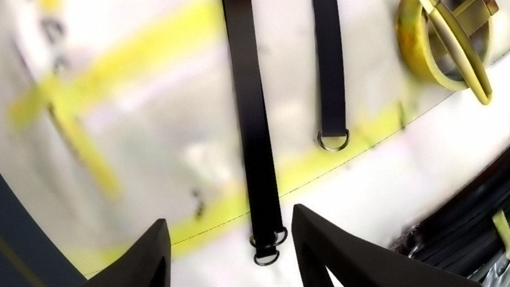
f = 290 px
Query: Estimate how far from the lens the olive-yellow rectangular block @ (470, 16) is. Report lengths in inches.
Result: ~6.3 inches
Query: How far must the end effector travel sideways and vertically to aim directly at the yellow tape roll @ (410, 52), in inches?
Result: 5.5 inches right; 2.1 inches up
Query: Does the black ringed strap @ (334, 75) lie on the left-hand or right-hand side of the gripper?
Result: Right
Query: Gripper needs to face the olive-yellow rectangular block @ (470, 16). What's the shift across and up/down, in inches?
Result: 7.5 inches right; 3.5 inches up
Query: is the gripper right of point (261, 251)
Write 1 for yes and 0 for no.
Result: 0
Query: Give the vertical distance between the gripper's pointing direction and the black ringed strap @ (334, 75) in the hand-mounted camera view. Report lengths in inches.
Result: 1.3 inches up
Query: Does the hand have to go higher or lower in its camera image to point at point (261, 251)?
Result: Down
